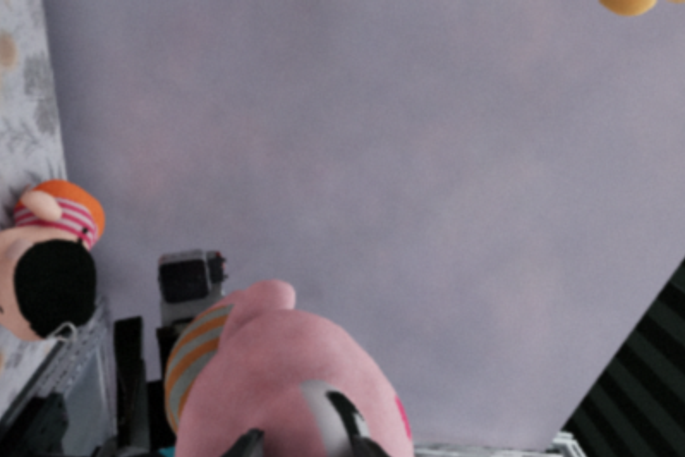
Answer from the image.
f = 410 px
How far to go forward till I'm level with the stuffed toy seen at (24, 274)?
21.6 centimetres.
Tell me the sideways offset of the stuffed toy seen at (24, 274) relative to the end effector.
23.4 centimetres left.
